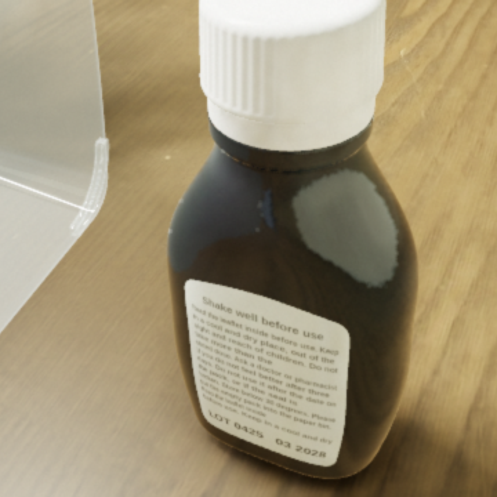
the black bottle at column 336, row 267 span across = 5.1 centimetres.
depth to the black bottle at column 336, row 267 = 12.9 centimetres.
